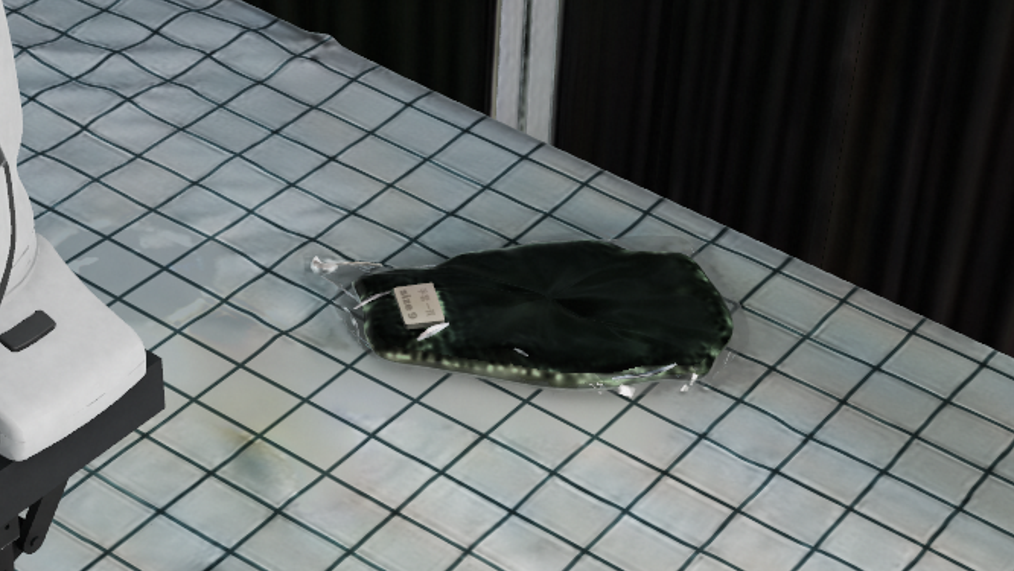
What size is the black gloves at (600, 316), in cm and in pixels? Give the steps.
Physical span ≈ 23.4 cm
Opposite edges: (347, 326), (742, 311)
Apparent span = √((742 − 347)² + (326 − 311)²) = 395 px
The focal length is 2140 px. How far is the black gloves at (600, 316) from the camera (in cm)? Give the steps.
Distance from the camera = focal length × physical span ÷ apparent span = 2140 × 23.4 ÷ 395 = 126.8 cm
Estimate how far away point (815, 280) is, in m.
1.326
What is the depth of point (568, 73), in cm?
182.5
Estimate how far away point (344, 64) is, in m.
1.474
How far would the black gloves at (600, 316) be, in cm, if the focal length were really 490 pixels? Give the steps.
Distance from the camera = focal length × physical span ÷ apparent span = 490 × 23.4 ÷ 395 = 29.0 cm
